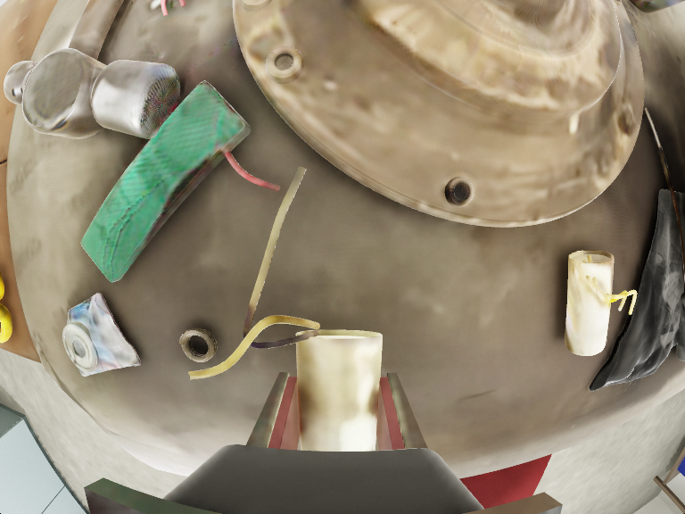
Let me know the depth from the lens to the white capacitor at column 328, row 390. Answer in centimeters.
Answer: Approximately 9.0 centimeters.
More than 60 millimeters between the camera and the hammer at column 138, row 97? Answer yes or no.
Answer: Yes.
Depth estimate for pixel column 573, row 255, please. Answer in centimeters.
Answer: Approximately 13.6 centimeters.
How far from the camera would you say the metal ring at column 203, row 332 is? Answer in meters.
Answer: Approximately 0.138 meters.
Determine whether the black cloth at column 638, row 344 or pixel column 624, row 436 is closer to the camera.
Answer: The black cloth at column 638, row 344.
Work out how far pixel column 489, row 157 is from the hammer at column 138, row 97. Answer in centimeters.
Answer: Approximately 13.9 centimeters.
